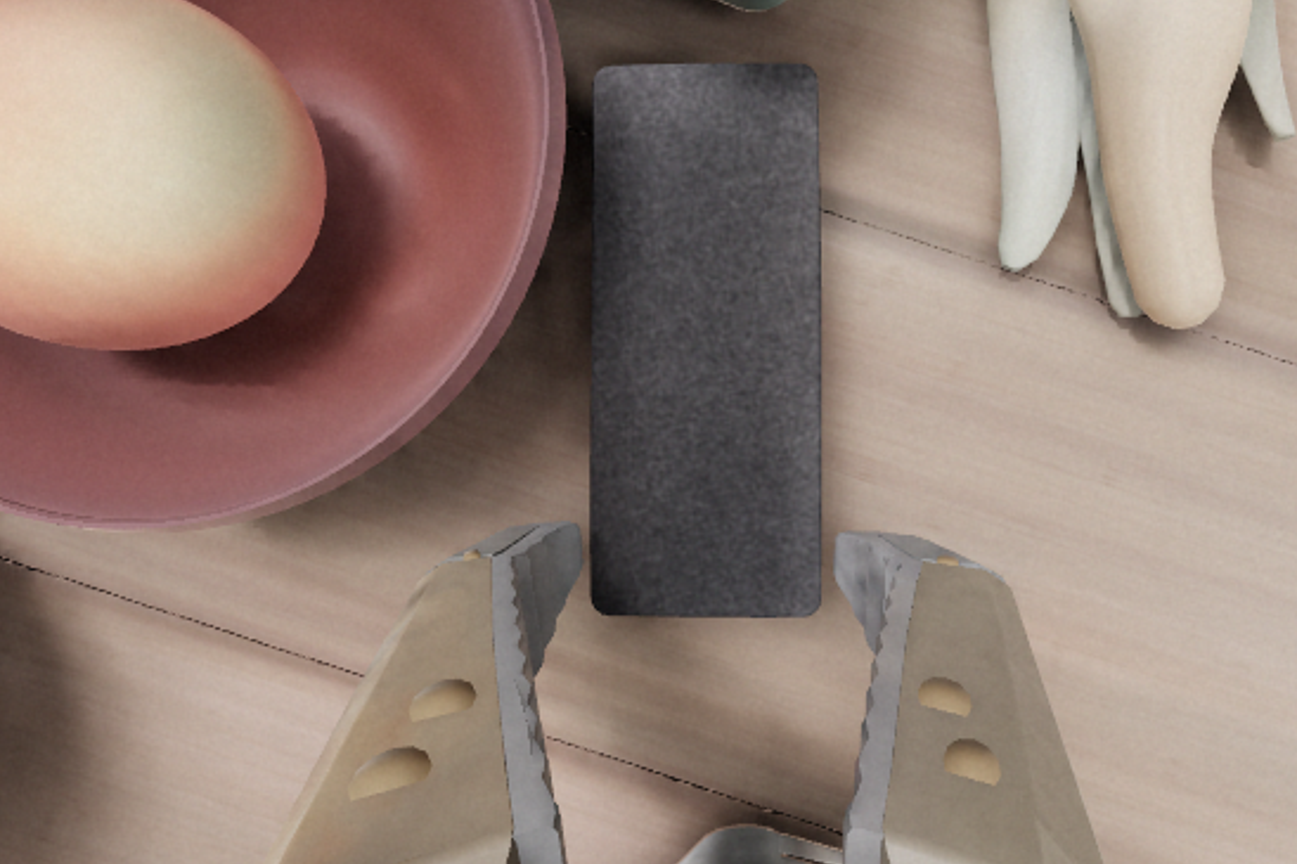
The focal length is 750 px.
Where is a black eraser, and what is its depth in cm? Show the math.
Location: (670, 263)
Edges: (705, 64), (705, 617)
Size in the image = 617 - 64 = 553 px
Real size ≈ 12.2 cm
Distance = focal length * real size / size in the image = 750 * 12.2 / 553 = 16.5 cm
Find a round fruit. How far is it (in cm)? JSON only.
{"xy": [199, 197], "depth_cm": 13.6}
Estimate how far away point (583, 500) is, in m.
0.193
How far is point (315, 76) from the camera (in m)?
0.190
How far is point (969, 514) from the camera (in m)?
0.193
